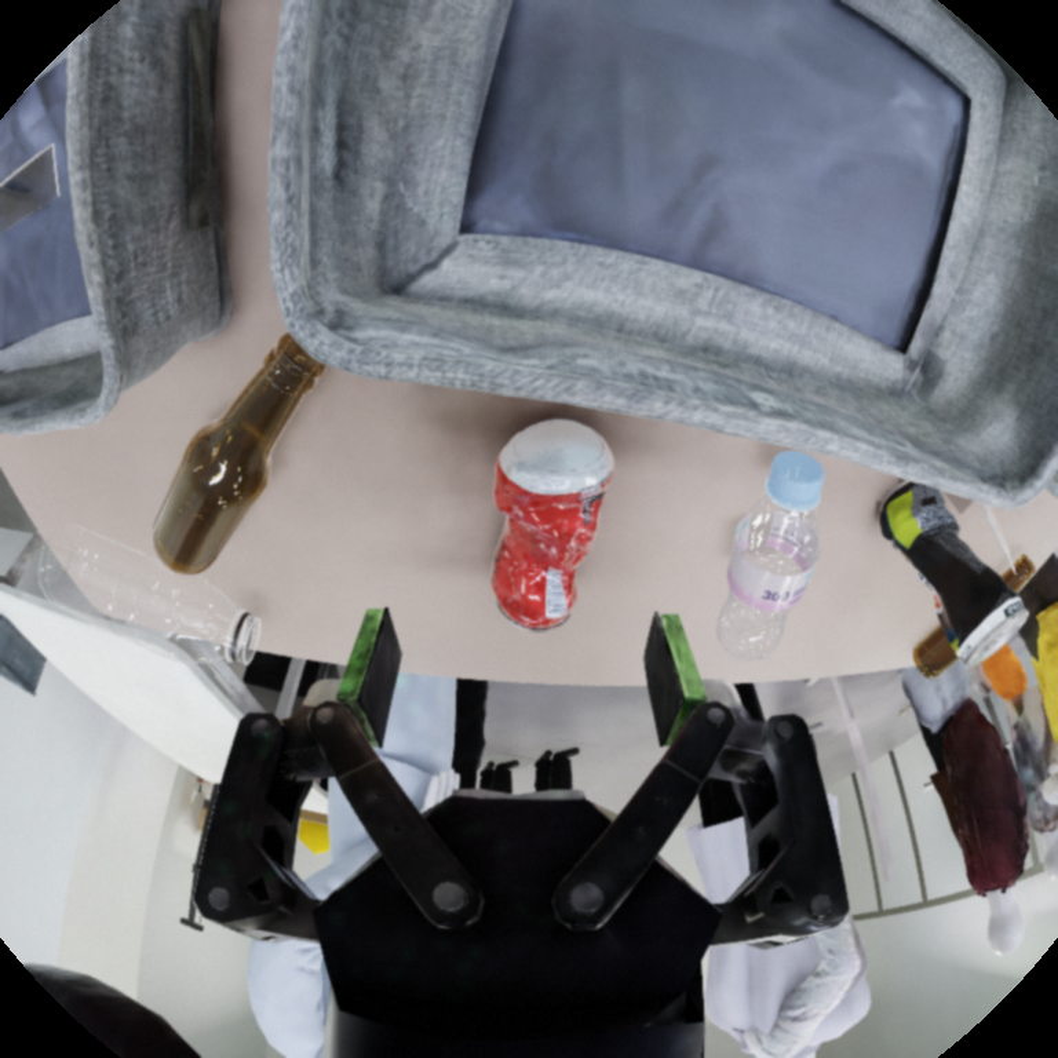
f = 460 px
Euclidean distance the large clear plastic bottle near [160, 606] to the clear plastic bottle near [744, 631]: 432 millimetres
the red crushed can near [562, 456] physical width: 48 millimetres
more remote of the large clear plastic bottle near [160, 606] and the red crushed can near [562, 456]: the large clear plastic bottle
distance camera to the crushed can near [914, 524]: 231 millimetres
